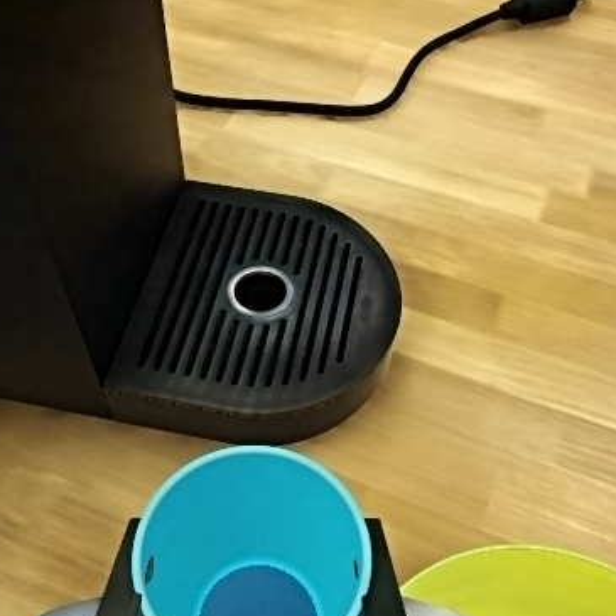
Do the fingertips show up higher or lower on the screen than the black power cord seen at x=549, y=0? The fingertips are lower in the image.
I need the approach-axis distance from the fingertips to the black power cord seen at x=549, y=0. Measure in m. Approximately 0.369 metres.
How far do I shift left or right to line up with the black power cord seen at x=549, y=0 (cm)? It comes to 17.7 centimetres right.
